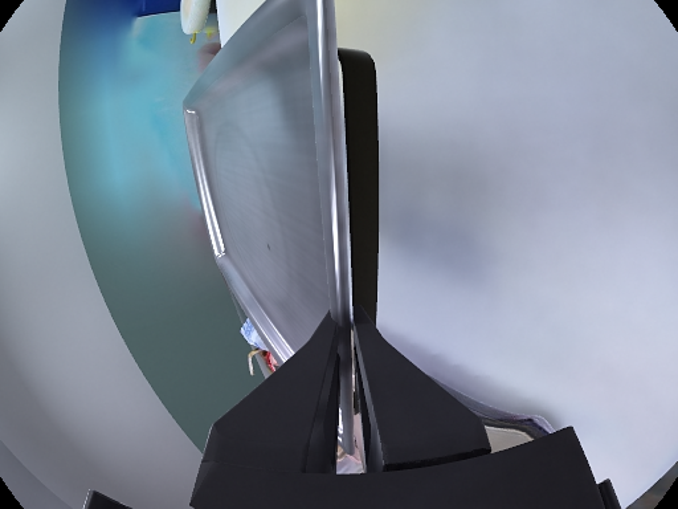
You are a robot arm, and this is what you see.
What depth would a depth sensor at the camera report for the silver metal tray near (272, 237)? 17.7 cm
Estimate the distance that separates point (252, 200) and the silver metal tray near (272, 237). 3.5 cm
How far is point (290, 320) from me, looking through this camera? 20.7 cm
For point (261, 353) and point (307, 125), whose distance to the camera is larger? point (261, 353)
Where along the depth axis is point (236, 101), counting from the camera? 15.7 cm
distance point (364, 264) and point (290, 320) 11.8 cm
